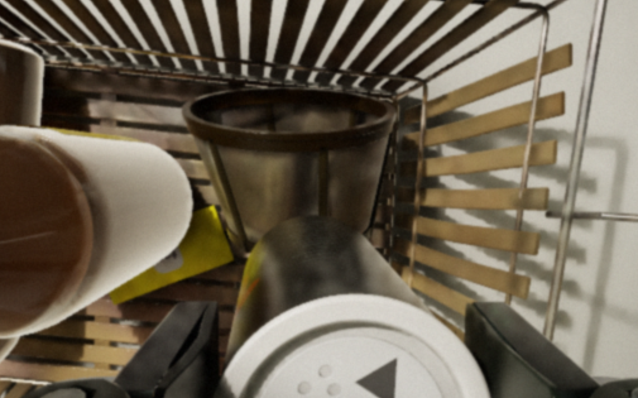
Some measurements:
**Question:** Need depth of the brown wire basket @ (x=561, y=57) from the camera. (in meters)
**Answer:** 0.209

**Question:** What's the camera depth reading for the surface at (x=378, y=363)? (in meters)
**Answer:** 0.086

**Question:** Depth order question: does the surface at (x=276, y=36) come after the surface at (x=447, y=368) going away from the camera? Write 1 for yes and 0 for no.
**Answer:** 1

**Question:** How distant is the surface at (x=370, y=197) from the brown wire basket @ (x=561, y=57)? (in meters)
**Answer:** 0.089

